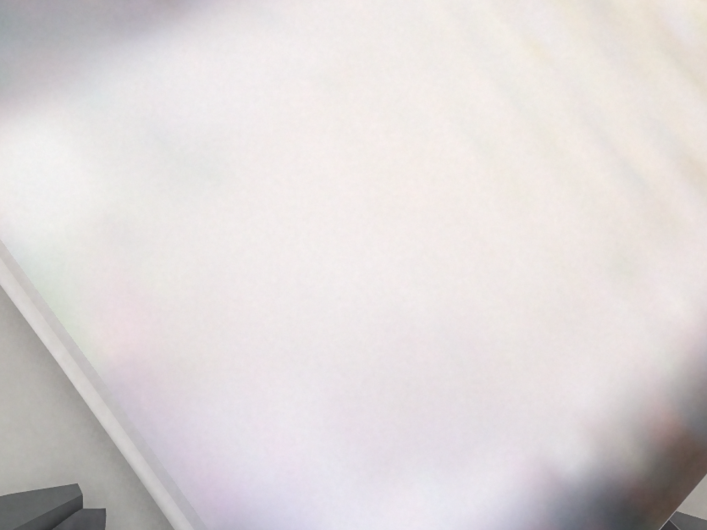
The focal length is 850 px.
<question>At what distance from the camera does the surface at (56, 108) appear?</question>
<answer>106 mm</answer>
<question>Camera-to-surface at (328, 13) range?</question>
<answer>129 mm</answer>
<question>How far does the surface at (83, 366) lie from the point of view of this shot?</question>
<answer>93 mm</answer>
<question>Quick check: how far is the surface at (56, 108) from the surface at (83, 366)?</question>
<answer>34 mm</answer>
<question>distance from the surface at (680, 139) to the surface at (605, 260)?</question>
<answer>29 mm</answer>
